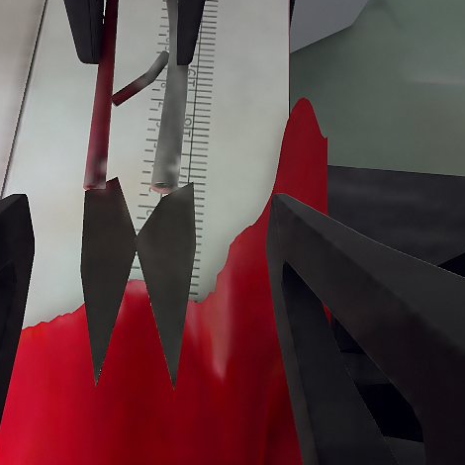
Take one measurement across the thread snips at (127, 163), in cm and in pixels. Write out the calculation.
Physical size ≈ 2.1 cm
Edges: (86, 162), (180, 166)
Size in the image = √((180 - 86)² + (166 - 162)²) = 94 px
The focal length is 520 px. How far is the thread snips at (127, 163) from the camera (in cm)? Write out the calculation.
Depth = focal length × physical size / size in the image = 520 × 2.1 / 94 = 11.6 cm
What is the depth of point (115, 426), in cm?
17.4
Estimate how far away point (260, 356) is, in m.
0.18
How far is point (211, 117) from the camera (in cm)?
22.3
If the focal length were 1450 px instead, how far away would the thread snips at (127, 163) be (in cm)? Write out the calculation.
Depth = focal length × physical size / size in the image = 1450 × 2.1 / 94 = 32.4 cm
